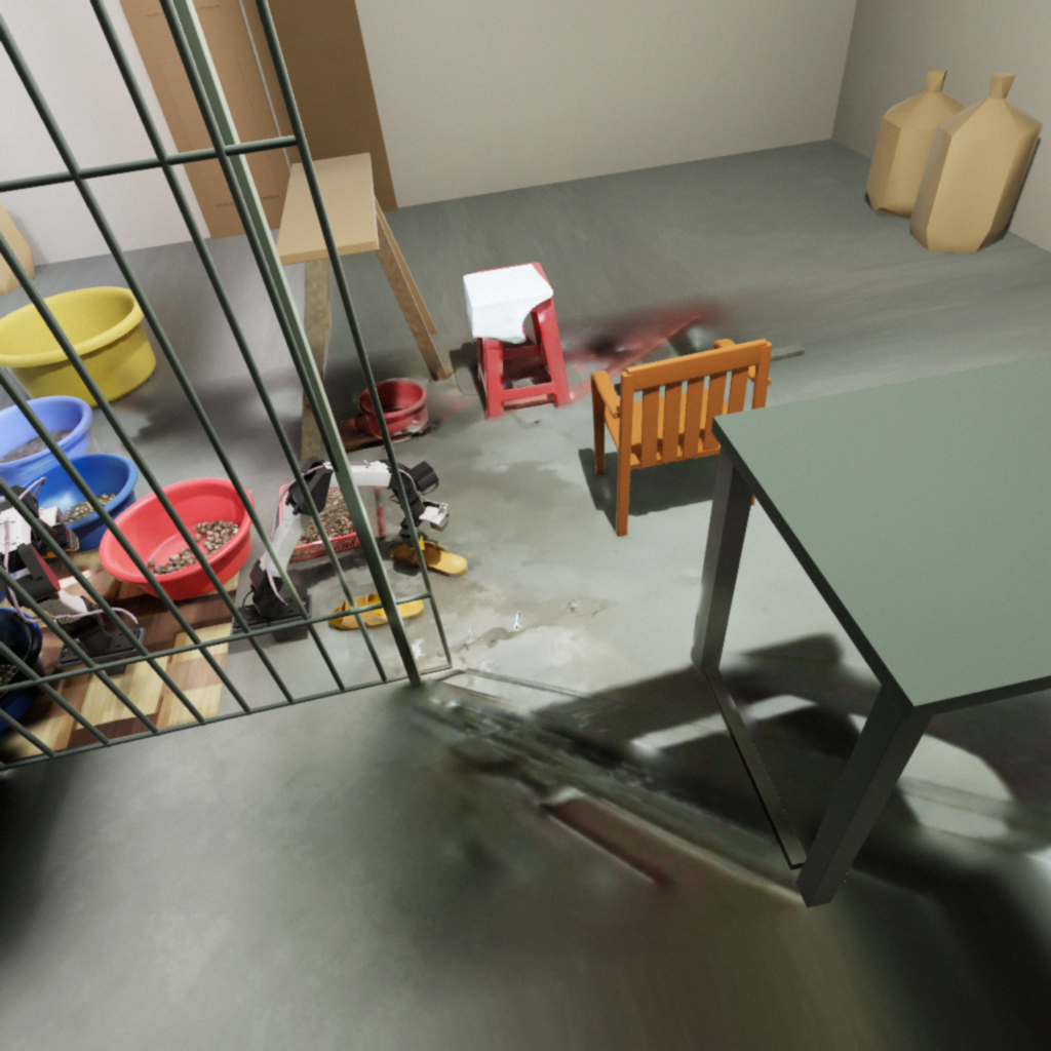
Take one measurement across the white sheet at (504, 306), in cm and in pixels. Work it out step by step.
Actual span ≈ 27.4 cm
Edge pixels: (467, 313), (545, 300)
Span in the image = √((545 − 467)² + (313 − 300)²) = 79 px
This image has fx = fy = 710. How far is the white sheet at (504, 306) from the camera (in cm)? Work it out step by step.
Depth = focal length × actual span / span in the image = 710 × 27.4 / 79 = 246.3 cm
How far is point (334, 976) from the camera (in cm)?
137.4
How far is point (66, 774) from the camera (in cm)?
175.4
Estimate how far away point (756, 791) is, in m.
1.550
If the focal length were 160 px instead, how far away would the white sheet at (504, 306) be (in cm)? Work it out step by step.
Depth = focal length × actual span / span in the image = 160 × 27.4 / 79 = 55.5 cm
